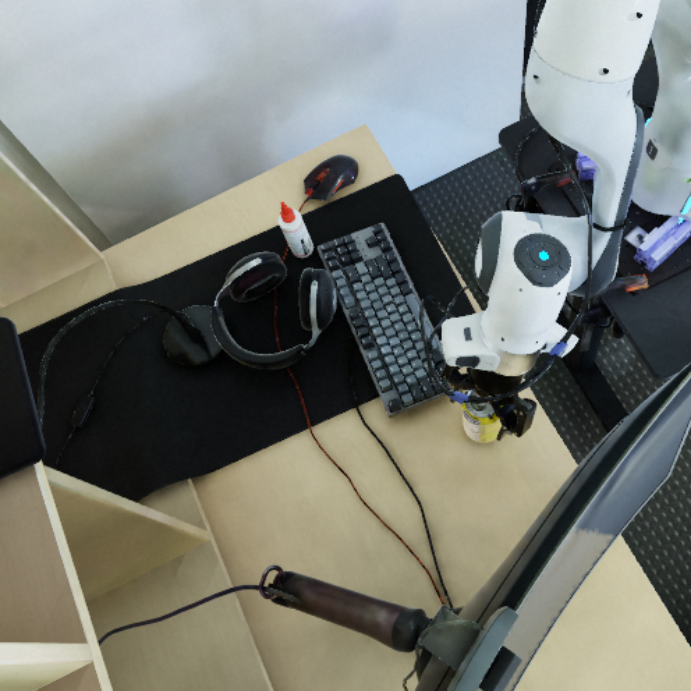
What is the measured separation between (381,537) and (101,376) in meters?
0.581

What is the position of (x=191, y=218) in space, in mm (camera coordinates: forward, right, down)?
(1455, -296, -245)

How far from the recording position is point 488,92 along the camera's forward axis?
2.064m

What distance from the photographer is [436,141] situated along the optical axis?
214.6 cm

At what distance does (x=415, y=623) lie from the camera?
2.424 feet

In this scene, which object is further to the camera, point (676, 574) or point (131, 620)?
point (676, 574)

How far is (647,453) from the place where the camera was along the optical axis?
699 mm

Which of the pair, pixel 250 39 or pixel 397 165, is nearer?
pixel 250 39

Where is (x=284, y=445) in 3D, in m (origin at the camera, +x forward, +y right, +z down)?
(1.230, -0.101, 0.171)

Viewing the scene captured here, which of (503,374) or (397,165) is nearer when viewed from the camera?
(503,374)

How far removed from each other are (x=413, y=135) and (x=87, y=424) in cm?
125.3

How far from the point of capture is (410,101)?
6.442 feet

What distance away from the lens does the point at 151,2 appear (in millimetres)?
1457

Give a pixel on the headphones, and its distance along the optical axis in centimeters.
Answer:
(268, 275), 127.4 centimeters

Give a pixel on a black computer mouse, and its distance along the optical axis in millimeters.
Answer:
(330,183), 1391 millimeters

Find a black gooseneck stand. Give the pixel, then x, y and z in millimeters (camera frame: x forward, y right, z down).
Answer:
(201,337), at (1314, -254, -11)

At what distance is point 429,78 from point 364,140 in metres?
0.582

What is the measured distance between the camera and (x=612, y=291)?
4.125 feet

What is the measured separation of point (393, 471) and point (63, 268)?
73.6 cm

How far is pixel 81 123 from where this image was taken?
1614mm
